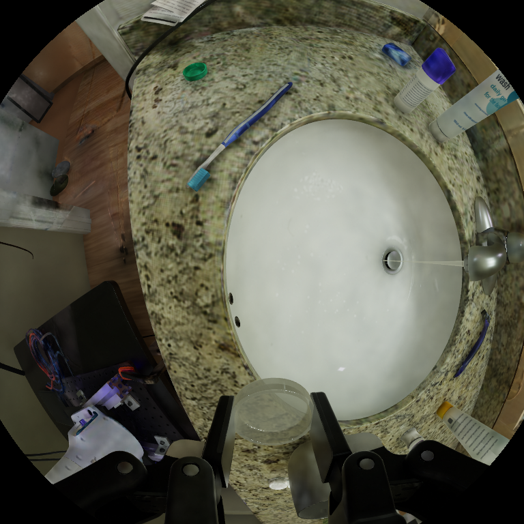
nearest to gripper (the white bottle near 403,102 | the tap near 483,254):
the tap
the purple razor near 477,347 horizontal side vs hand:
right
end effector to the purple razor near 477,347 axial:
11.0 centimetres
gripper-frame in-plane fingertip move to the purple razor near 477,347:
34.6 centimetres right, 7.6 centimetres down
